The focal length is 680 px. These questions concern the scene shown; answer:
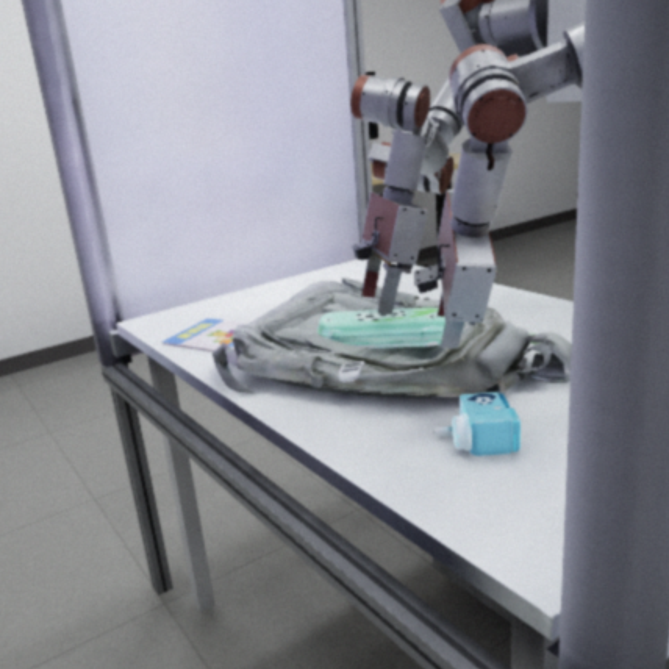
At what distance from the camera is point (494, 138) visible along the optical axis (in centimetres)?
71.0

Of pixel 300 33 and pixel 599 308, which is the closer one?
pixel 599 308

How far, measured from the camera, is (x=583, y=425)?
0.47 metres

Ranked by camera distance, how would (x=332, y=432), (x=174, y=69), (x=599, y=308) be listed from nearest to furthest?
(x=599, y=308)
(x=332, y=432)
(x=174, y=69)

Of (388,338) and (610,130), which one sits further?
(388,338)

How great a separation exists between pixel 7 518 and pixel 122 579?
21.98 inches

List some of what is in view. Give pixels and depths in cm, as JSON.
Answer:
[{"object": "blue pencil sharpener", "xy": [493, 432], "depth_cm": 81.6}]

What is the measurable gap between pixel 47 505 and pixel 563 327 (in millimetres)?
1710

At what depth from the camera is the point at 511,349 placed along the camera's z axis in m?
0.98

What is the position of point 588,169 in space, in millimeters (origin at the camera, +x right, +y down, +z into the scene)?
(151, -98, 411)

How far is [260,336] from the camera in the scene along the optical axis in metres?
1.09

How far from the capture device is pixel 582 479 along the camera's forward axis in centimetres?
47.9

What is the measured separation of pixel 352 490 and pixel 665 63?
56.8 centimetres

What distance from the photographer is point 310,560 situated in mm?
878

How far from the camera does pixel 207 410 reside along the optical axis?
8.899 ft

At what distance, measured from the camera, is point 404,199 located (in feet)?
3.40

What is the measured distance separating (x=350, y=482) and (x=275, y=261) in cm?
100.4

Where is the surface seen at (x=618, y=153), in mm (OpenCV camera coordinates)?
(161, -103, 393)
